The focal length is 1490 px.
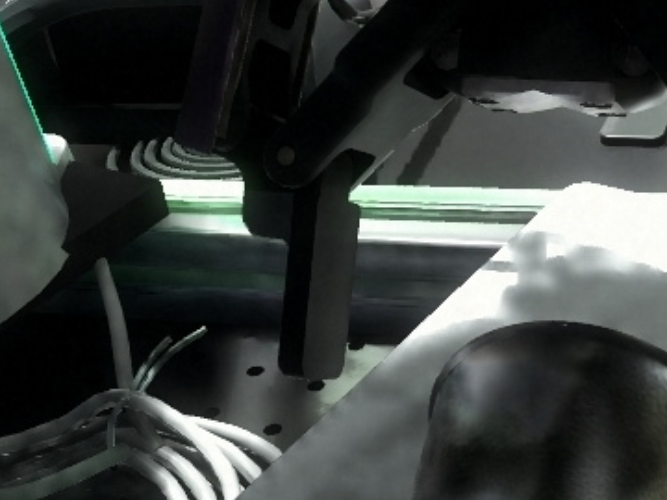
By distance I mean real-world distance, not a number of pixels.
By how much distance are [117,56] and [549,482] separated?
0.477m

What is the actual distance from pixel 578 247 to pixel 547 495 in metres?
0.197

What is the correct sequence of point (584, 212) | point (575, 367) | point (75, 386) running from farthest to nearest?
point (75, 386) → point (584, 212) → point (575, 367)

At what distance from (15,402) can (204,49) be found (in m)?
0.245

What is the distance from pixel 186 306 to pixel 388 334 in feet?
0.253

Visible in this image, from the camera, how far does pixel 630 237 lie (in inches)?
18.41

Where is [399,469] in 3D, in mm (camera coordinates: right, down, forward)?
(17, 56, 384)

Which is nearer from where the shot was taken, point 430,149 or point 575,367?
point 575,367

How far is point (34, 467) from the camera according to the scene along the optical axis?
46.3 centimetres

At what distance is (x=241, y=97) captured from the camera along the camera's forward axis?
0.314 metres

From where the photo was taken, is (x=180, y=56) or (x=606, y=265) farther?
(x=180, y=56)

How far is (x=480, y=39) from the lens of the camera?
0.294 m

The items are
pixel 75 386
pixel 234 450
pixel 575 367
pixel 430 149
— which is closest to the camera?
pixel 575 367

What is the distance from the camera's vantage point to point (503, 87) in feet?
0.961

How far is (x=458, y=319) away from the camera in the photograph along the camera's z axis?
0.439 metres

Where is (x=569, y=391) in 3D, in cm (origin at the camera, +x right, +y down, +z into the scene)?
(4.7, 2.8, 29.6)

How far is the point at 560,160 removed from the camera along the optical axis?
2.100 ft

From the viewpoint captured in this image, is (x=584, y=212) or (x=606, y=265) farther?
(x=584, y=212)

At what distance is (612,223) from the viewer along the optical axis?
477 millimetres

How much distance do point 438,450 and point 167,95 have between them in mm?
441

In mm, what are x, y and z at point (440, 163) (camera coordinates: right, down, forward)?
(47, -38, 655)

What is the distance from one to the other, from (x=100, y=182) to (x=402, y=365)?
17.0 cm

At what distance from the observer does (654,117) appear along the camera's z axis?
649 mm
